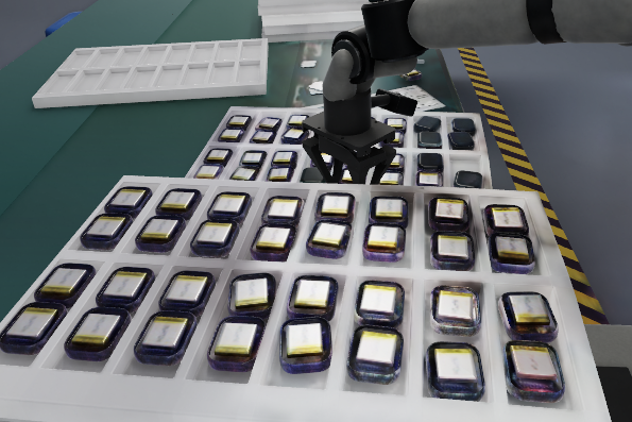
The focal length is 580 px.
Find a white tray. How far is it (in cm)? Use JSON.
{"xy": [120, 63], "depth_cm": 129.8}
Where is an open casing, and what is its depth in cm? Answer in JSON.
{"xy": [398, 215], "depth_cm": 56.7}
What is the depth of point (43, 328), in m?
0.45
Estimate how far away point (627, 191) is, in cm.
202.3
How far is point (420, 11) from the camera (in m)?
0.54
